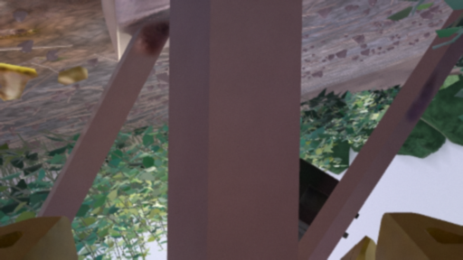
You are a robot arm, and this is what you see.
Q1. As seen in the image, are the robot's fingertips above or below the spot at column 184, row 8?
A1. below

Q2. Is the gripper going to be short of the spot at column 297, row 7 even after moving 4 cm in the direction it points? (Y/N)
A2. N

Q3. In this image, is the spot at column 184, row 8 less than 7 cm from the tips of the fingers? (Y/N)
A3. Y

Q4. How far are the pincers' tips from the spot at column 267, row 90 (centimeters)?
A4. 2.8 cm

